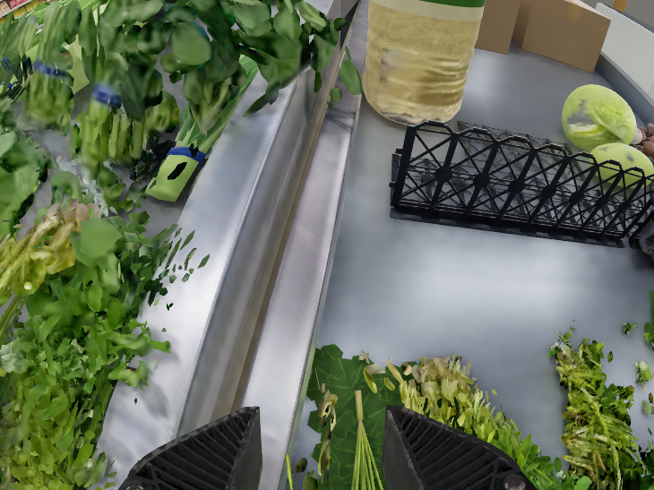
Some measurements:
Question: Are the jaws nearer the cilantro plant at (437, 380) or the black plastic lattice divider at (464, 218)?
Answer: cilantro plant

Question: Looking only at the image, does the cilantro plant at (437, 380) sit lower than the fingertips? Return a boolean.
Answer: False

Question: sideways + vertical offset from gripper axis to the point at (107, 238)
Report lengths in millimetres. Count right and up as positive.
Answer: [-115, +60]

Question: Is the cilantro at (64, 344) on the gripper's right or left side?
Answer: left

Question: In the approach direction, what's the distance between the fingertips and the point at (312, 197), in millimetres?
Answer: 212

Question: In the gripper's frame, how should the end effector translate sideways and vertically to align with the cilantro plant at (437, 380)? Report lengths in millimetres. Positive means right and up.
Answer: [+97, -59]

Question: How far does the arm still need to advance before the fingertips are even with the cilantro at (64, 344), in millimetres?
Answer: 50

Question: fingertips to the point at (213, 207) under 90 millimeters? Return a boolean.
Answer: False

